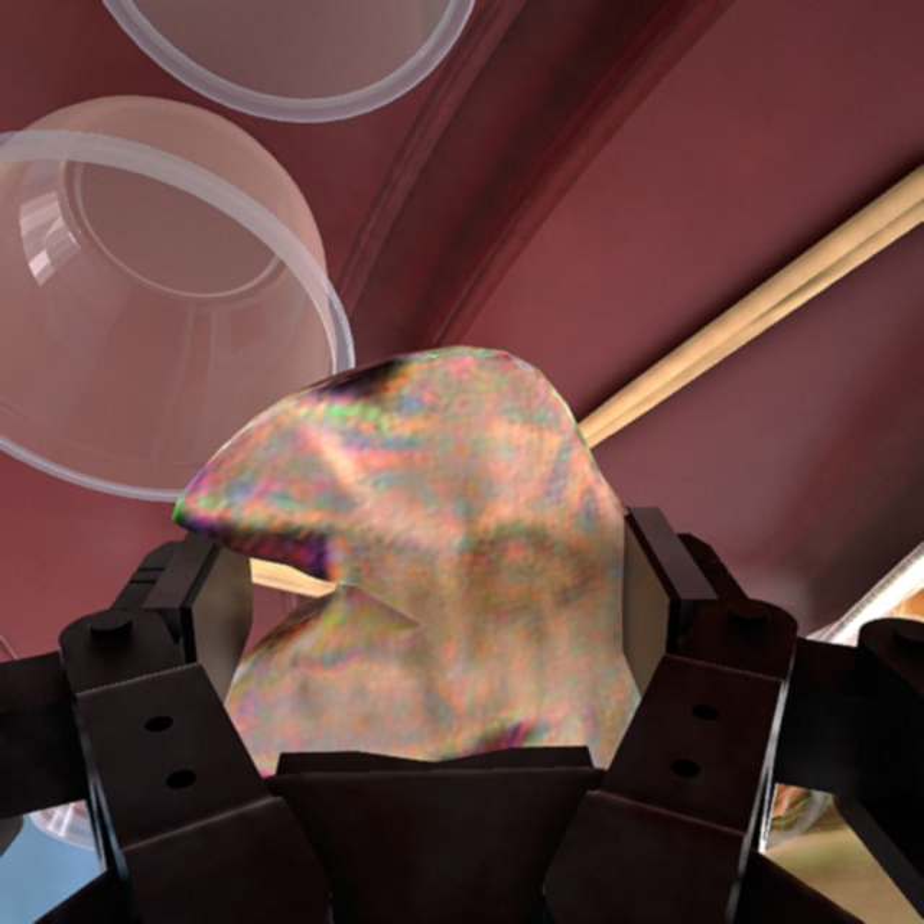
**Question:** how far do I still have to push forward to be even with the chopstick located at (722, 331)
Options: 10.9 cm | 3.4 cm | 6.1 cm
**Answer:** 10.9 cm

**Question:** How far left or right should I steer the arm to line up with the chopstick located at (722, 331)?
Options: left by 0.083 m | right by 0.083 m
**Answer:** right by 0.083 m

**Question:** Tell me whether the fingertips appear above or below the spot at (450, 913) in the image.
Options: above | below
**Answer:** above

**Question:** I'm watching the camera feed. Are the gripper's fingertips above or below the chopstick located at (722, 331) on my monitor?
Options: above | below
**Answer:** below

